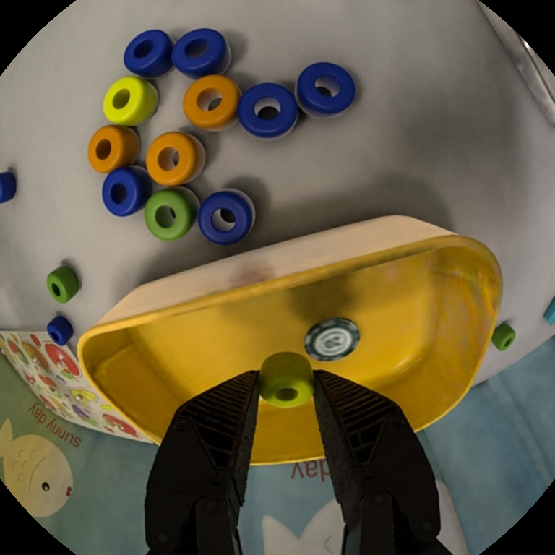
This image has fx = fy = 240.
wrist-cam end effector alignment to the green bead at (x=165, y=221): 6 centimeters left, 8 centimeters up
the green bead at (x=165, y=221) depth estimate: 12 centimeters
